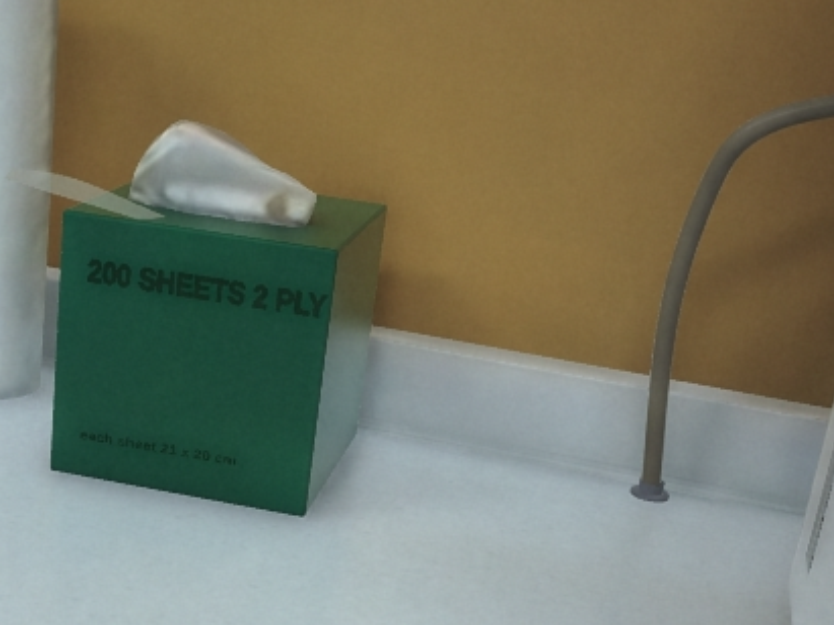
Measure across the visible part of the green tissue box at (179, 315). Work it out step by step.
Real size ≈ 15.5 cm
Opposite edges: (156, 488), (206, 125)
Apparent size = √((206 − 156)² + (488 − 125)²) = 366 px
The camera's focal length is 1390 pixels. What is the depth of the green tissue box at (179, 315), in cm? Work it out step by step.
Distance = focal length × real size ÷ apparent size = 1390 × 15.5 ÷ 366 = 58.9 cm
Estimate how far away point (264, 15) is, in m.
0.671
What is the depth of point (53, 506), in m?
0.577
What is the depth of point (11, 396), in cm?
69.1
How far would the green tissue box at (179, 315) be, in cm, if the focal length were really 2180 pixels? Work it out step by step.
Distance = focal length × real size ÷ apparent size = 2180 × 15.5 ÷ 366 = 92.3 cm
